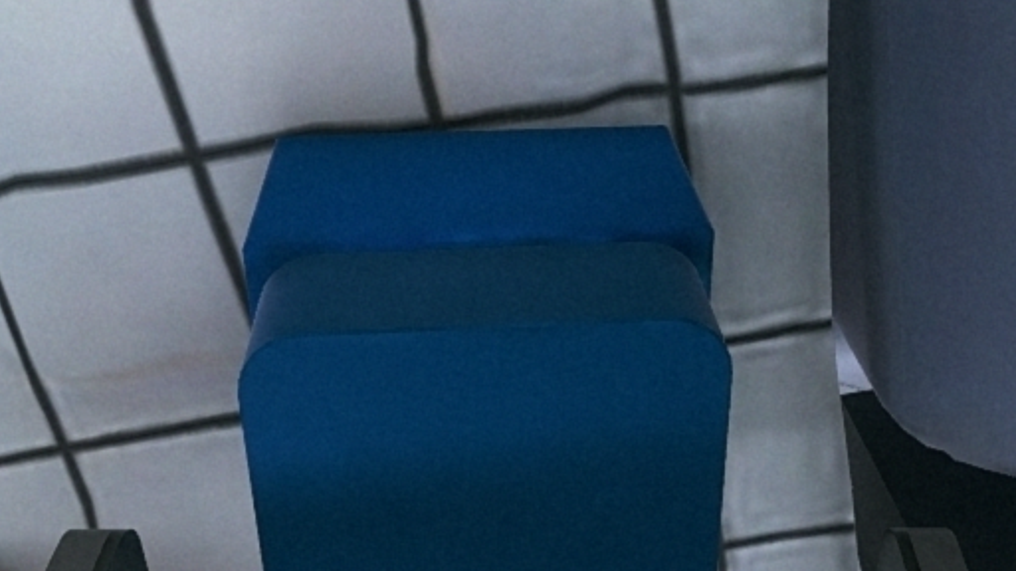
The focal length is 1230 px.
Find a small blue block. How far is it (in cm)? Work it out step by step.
Location: (414, 512)
Endpoints: (241, 421), (730, 406)
Size in the image = sqrt((730 - 241)**2 + (421 - 406)**2) = 489 px
True size ~ 5.8 cm
Distance from the camera = focal length * true size / size in the image = 1230 * 5.8 / 489 = 14.6 cm
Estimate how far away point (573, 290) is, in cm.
14.9
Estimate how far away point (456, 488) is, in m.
0.152
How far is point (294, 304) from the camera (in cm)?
14.6
